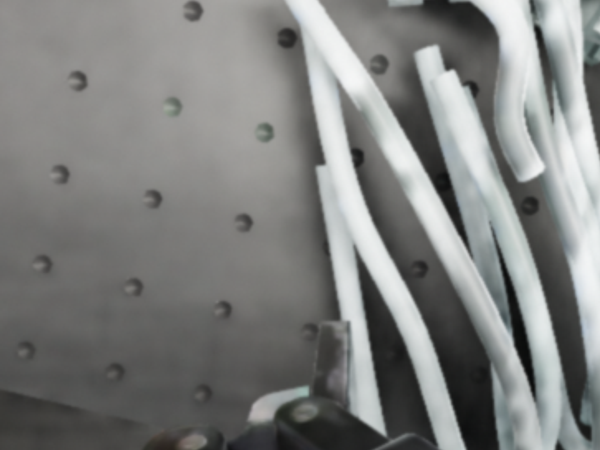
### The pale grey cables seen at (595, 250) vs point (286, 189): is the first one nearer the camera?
yes

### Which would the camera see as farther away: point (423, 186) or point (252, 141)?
point (252, 141)

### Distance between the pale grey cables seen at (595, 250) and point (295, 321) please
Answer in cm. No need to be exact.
8

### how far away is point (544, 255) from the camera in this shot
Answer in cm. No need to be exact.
19

